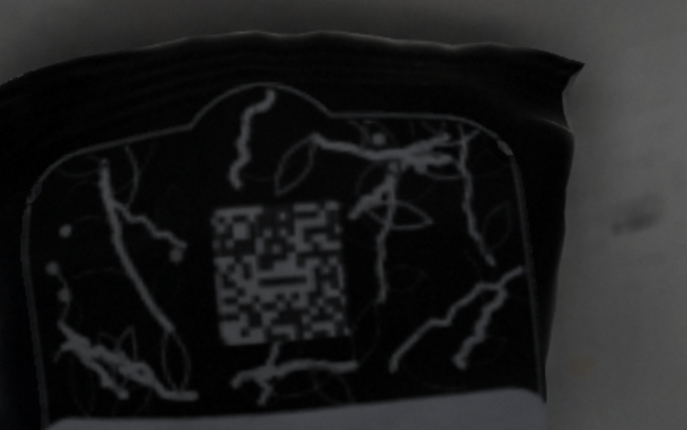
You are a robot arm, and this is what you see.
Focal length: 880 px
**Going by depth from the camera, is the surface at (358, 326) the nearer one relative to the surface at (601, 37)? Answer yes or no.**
Yes

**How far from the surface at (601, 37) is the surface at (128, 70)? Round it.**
Close to 6 centimeters.

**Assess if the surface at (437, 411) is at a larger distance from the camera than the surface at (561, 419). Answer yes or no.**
No

